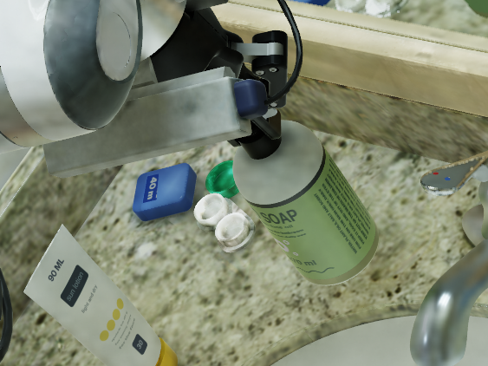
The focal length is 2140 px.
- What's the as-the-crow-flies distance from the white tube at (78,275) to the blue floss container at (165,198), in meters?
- 0.19 metres
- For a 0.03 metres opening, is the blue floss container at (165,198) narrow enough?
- no
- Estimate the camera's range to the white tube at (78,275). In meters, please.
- 1.57 metres
